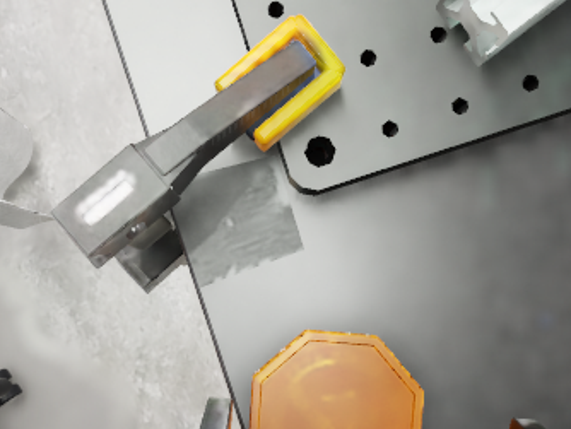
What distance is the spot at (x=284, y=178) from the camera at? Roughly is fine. 22cm.
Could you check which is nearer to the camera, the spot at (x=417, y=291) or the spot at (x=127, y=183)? The spot at (x=127, y=183).
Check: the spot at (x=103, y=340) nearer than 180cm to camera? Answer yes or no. Yes.
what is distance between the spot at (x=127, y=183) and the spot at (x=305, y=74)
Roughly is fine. 7cm.
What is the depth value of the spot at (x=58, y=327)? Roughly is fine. 98cm.
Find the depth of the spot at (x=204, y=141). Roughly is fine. 17cm.
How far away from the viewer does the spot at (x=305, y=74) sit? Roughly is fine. 19cm.
